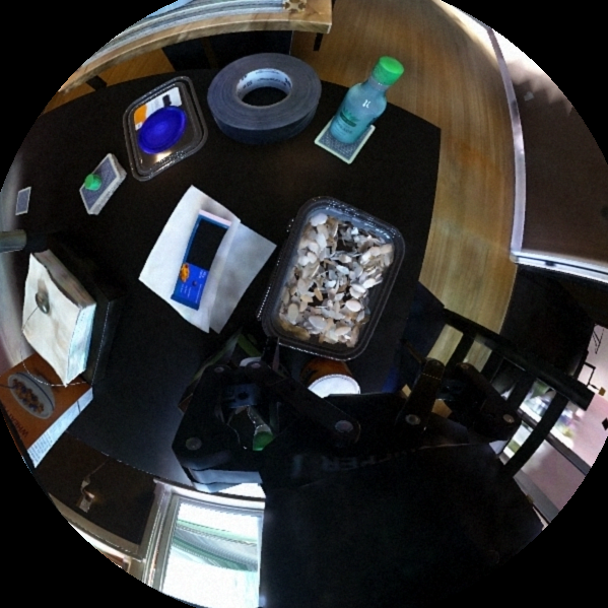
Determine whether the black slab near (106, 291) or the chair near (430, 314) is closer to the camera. The black slab.
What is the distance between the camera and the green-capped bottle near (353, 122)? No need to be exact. 20 centimeters.
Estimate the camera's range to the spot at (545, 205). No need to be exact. 83 centimeters.
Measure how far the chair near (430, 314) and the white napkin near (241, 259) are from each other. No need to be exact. 66 centimeters.
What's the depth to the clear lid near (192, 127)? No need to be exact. 24 centimeters.
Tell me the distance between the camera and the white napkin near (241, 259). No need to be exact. 30 centimeters.
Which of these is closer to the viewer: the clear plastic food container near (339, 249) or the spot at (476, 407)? The spot at (476, 407).
